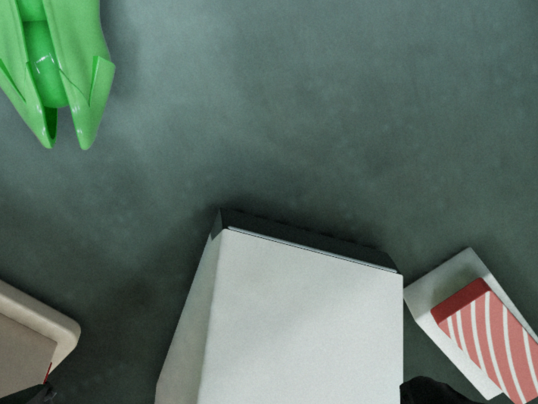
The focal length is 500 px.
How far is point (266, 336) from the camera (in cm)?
16.6
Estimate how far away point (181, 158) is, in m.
0.187
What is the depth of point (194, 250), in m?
0.208
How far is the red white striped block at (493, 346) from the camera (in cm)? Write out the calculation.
Actual size ≈ 2.5 cm
Opposite edges: (475, 363), (521, 324)
Apparent size = √((521 − 475)² + (363 − 324)²) = 60 px
Depth = focal length × actual size / apparent size = 500 × 2.5 / 60 = 20.8 cm
